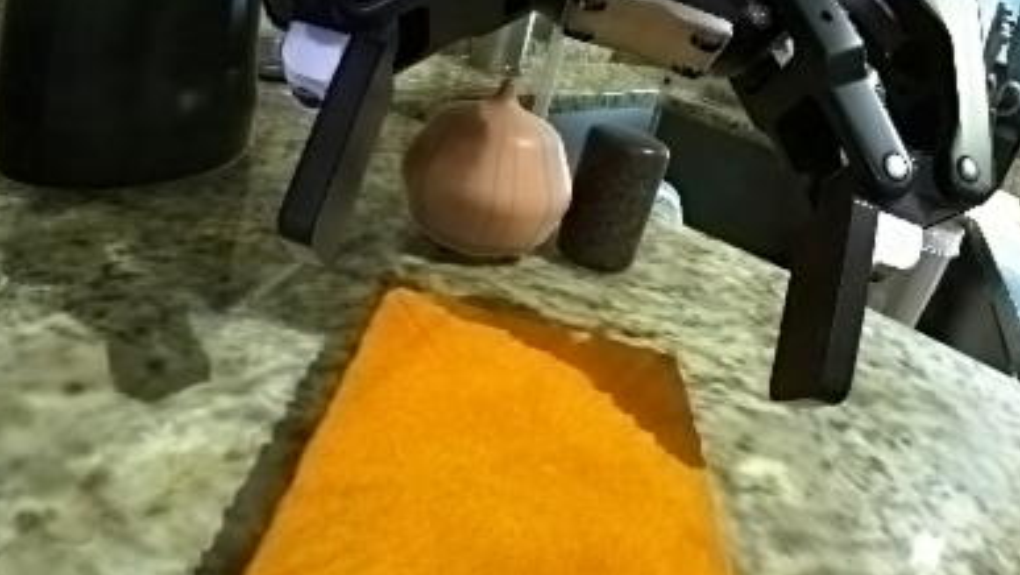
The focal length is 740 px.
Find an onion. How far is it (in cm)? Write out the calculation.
Pixel: (517, 183)
Opposite edges: (409, 213), (563, 143)
Span in pixels = √((563 − 409)² + (213 − 143)²) = 169 px
Real span ≈ 5.4 cm
Distance = focal length × real span / span in pixels = 740 × 5.4 / 169 = 23.6 cm
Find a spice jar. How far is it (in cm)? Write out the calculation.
Pixel: (599, 180)
Opposite edges: (586, 268), (632, 129)
Span in pixels = √((632 − 586)² + (268 − 129)²) = 146 px
Real span ≈ 5.0 cm
Distance = focal length × real span / span in pixels = 740 × 5.0 / 146 = 25.3 cm
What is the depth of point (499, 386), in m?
0.140
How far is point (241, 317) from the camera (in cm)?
17.5
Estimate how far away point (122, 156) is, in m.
0.217
